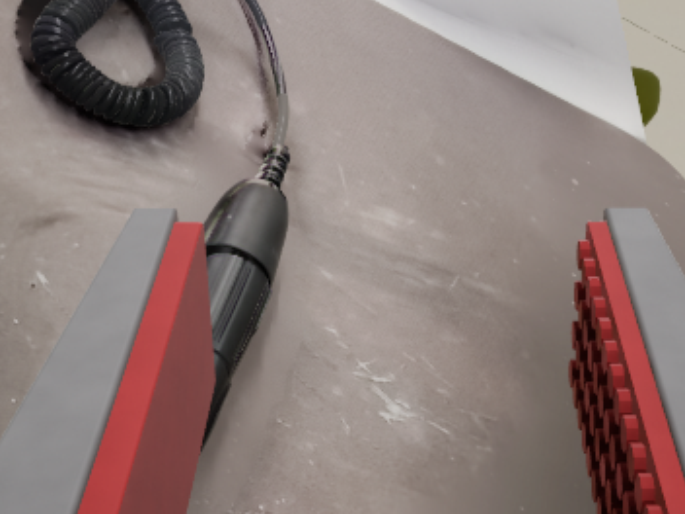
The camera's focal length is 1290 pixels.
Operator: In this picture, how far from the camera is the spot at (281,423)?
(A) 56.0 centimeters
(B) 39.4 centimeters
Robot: (B) 39.4 centimeters
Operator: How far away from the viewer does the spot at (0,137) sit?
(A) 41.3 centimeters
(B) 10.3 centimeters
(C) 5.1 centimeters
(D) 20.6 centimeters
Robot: (A) 41.3 centimeters
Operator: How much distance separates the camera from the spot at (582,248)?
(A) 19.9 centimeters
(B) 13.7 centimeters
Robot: (B) 13.7 centimeters
